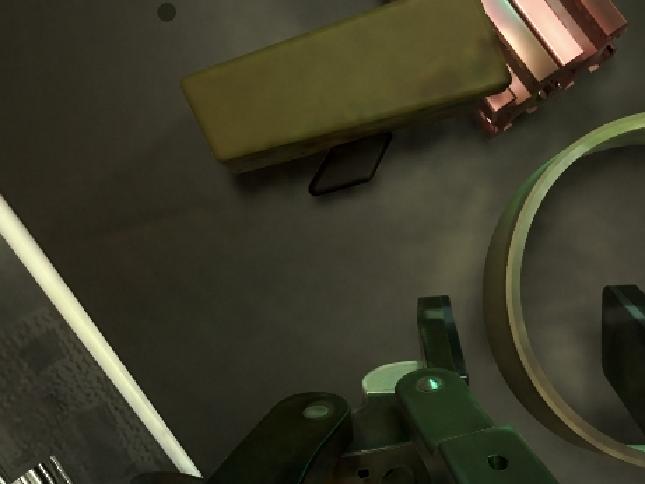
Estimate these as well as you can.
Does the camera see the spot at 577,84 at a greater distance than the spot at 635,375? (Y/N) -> Y
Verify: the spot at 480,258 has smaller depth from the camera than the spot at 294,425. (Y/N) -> N
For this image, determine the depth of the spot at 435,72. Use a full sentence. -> The distance from the camera to the spot at 435,72 is 17.1 cm.
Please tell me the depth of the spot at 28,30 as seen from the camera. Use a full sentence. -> The camera sees the spot at 28,30 at a depth of 20.5 cm.
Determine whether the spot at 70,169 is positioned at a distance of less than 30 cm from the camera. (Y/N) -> Y
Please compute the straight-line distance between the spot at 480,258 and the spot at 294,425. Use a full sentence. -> From the spot at 480,258 to the spot at 294,425 it is 9.6 cm.
